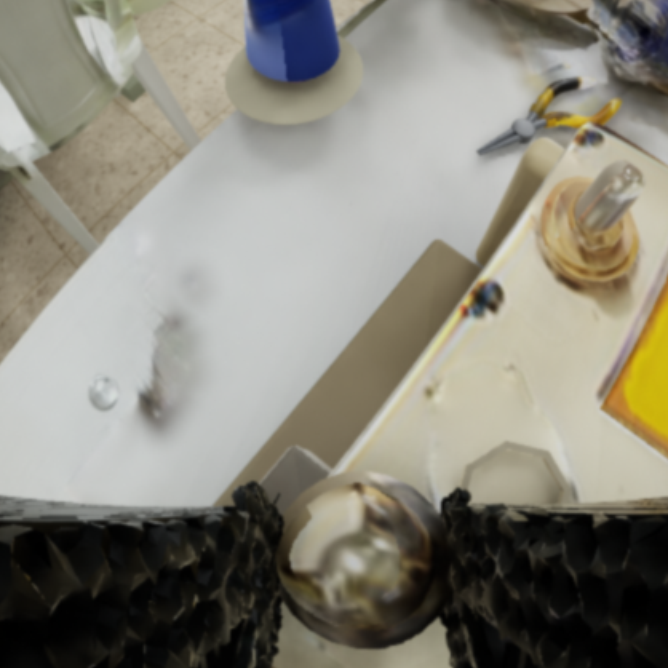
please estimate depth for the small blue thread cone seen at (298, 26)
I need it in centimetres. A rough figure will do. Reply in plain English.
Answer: From the viewpoint of this photo, the small blue thread cone seen at (298, 26) is 28 cm away.
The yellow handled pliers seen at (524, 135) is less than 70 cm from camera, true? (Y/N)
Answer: Y
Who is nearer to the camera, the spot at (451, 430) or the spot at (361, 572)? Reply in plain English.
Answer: In this photo, of the spot at (451, 430) and the spot at (361, 572), the one closer to the camera is the spot at (361, 572).
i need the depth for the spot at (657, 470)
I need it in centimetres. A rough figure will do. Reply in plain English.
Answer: From where the picture was taken, the spot at (657, 470) is about 9 cm away.
